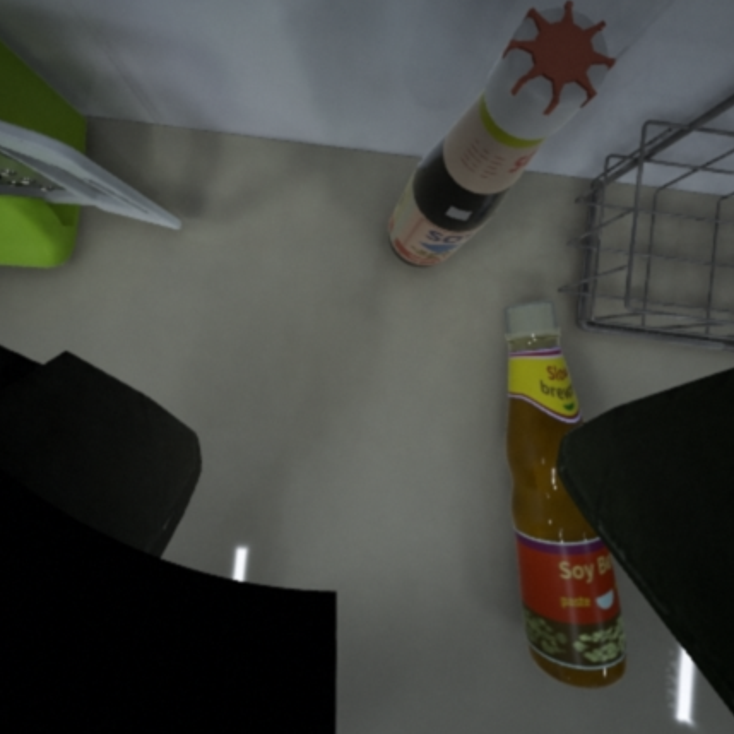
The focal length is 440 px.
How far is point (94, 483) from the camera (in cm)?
6.4
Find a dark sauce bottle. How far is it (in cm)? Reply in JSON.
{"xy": [447, 189], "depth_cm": 19.2}
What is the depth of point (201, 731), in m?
0.016
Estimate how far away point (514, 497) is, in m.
0.281
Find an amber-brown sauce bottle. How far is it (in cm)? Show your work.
Pixel: (577, 565)
Endpoints: (524, 332), (584, 687)
Size in pixels = sqrt((584 - 524)**2 + (687 - 332)**2) = 360 px
Real size ~ 20.6 cm
Distance from the camera = focal length * real size / size in pixels = 440 * 20.6 / 360 = 25.2 cm
